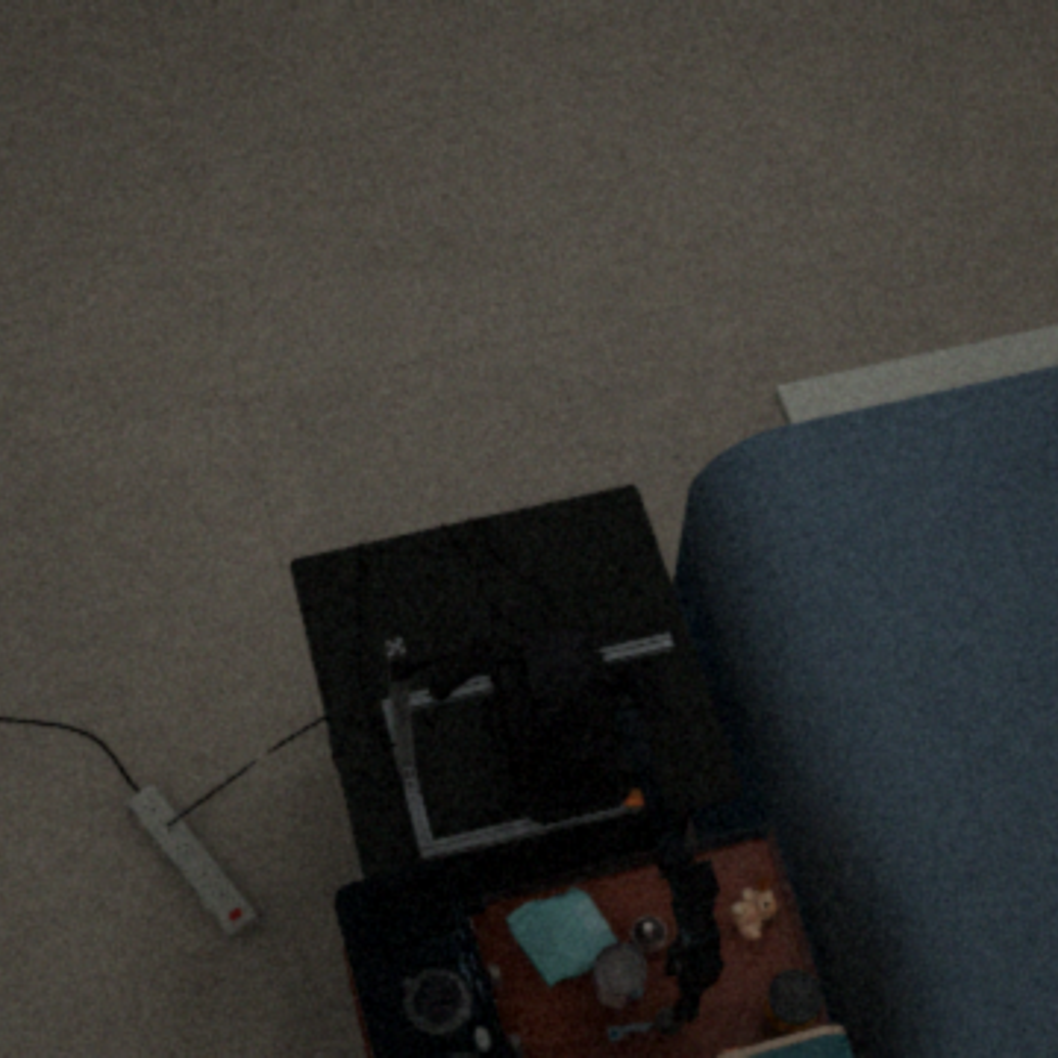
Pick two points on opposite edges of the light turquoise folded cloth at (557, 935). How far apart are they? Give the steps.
Actual size ≈ 11.1 cm
Opposite edges: (526, 957), (599, 908)
Size in the image = √((599 - 526)² + (957 - 908)²) = 88 px
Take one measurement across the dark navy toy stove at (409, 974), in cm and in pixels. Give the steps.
Actual size ≈ 15.6 cm
Opposite edges: (355, 988), (481, 958)
Size in the image = √((481 - 355)² + (988 - 958)²) = 130 px
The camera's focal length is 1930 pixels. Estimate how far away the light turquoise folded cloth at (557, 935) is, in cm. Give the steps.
Distance = focal length · actual size / size in the image = 1930 · 11.1 / 88 = 243.4 cm
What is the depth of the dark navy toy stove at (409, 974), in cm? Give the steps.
Distance = focal length · actual size / size in the image = 1930 · 15.6 / 130 = 231.6 cm
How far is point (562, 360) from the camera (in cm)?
369.9
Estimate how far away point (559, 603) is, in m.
2.693
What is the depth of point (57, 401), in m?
3.650
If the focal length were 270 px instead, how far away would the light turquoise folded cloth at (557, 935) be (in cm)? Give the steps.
Distance = focal length · actual size / size in the image = 270 · 11.1 / 88 = 34.1 cm
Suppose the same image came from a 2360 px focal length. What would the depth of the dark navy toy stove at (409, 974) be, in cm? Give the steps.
Distance = focal length · actual size / size in the image = 2360 · 15.6 / 130 = 283.2 cm
